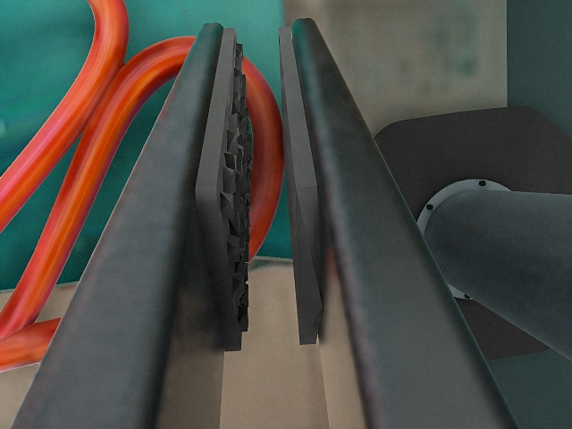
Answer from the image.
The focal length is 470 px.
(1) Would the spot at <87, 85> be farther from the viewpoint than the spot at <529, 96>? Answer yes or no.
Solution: no
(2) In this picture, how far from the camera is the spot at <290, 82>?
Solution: 0.063 m
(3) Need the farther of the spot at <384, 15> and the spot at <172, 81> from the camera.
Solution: the spot at <384, 15>
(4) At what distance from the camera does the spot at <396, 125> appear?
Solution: 0.817 m
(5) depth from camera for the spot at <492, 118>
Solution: 0.819 m
